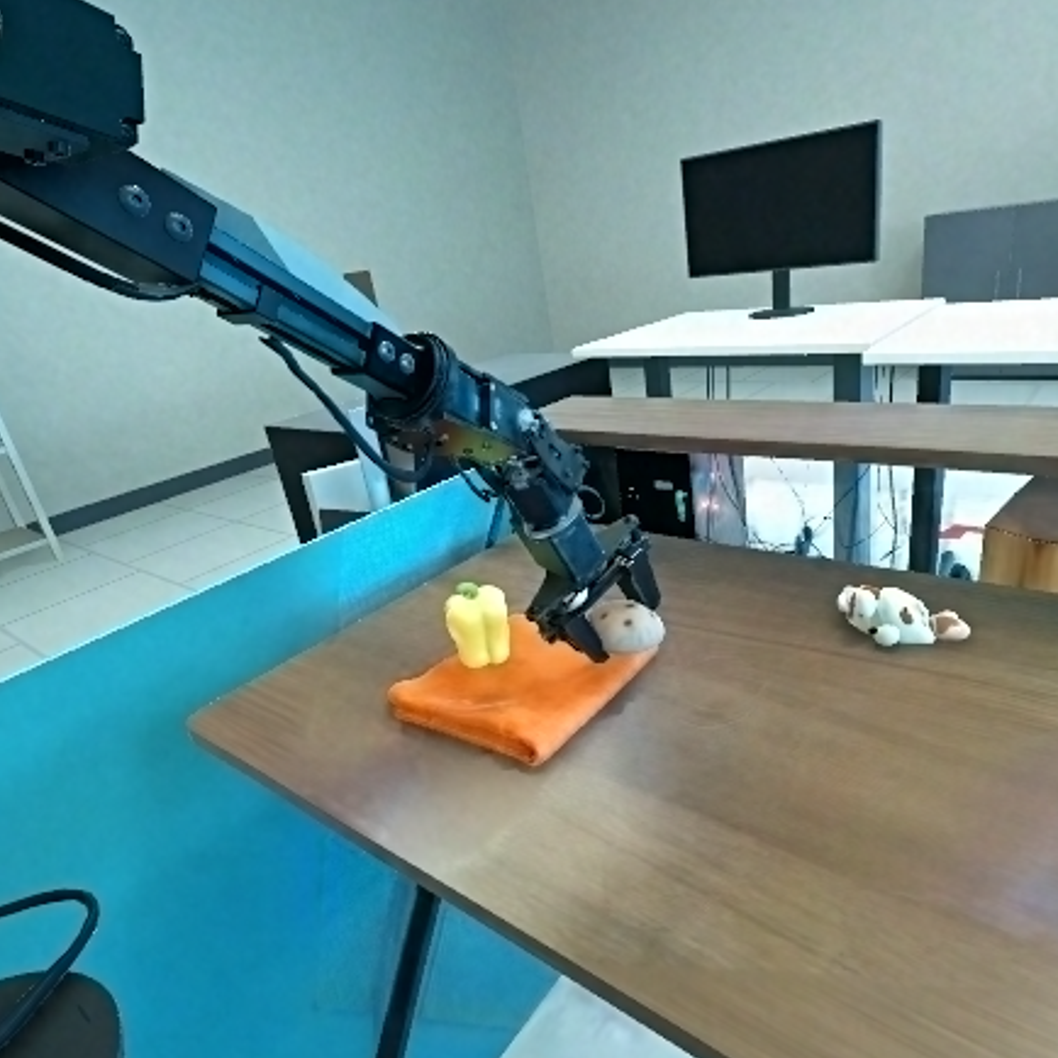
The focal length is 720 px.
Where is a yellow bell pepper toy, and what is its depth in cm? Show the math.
Location: (469, 617)
Edges: (471, 583), (483, 665)
Span in the image = sqrt((483 - 471)^2 + (665 - 583)^2) = 83 px
Real span ≈ 6.2 cm
Distance = focal length * real span / span in the image = 720 * 6.2 / 83 = 53.8 cm
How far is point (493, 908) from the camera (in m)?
0.37
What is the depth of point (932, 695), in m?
0.47
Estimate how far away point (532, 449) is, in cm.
40.9
